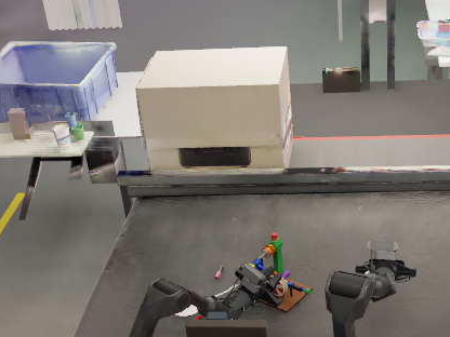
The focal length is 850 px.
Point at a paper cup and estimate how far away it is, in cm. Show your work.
Location: (61, 131)
Endpoints: (60, 124), (63, 149)
Size in the image = √((63 − 60)² + (149 − 124)²) = 25 px
True size ≈ 11.2 cm
Depth = focal length × true size / size in the image = 850 × 11.2 / 25 = 380.8 cm
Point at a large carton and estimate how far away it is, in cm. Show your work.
Location: (173, 93)
Endpoints: (138, 112), (290, 107)
Size in the image = √((290 − 138)² + (112 − 107)²) = 152 px
True size ≈ 56.2 cm
Depth = focal length × true size / size in the image = 850 × 56.2 / 152 = 314.3 cm
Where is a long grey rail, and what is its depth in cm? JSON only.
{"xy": [212, 179], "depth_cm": 308.3}
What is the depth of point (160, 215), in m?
3.034
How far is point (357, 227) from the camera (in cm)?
286.8
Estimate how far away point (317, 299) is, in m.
2.565
